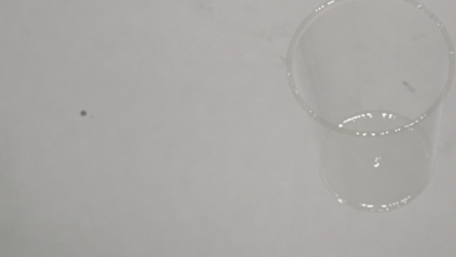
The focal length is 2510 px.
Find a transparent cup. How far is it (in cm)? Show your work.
Position in the image: (399, 89)
Opposite edges: (307, 124), (454, 71)
Span in pixels = √((454 - 307)² + (124 - 71)²) = 156 px
Real span ≈ 6.9 cm
Depth = focal length × real span / span in pixels = 2510 × 6.9 / 156 = 111.0 cm
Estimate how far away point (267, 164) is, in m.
1.167
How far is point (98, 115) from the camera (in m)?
1.185
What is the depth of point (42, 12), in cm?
121.6
